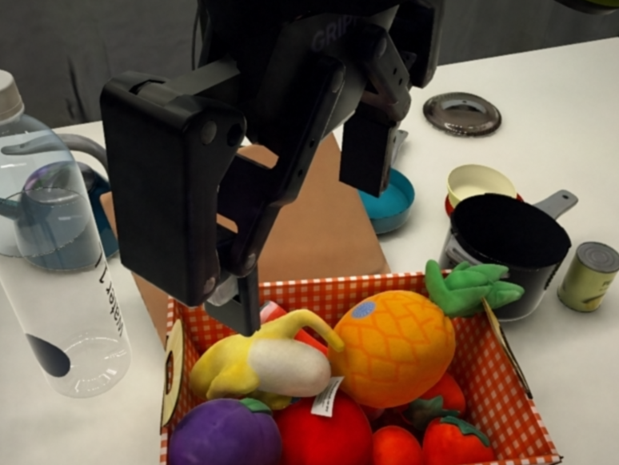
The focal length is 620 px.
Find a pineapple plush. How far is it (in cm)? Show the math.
Location: (379, 354)
Opposite edges: (374, 295), (439, 379)
Size in pixels = sqrt((439 - 374)^2 + (379 - 295)^2) = 106 px
Actual size: about 8.1 cm
Distance = focal length * actual size / size in pixels = 620 * 8.1 / 106 = 47.4 cm
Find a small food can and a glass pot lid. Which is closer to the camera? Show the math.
Small food can: pixel (593, 269), depth: about 59.4 cm
Glass pot lid: pixel (447, 113), depth: about 88.4 cm
Comparison: 59.4 < 88.4
Closer to the camera: small food can
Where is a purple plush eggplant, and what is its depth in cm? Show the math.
Location: (205, 435)
Opposite edges: (168, 449), (281, 438)
Size in pixels = sqrt((281 - 168)^2 + (449 - 438)^2) = 114 px
Actual size: about 7.9 cm
Distance = focal length * actual size / size in pixels = 620 * 7.9 / 114 = 43.0 cm
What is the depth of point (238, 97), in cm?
15.7
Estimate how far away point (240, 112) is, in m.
0.146
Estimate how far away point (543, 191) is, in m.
0.779
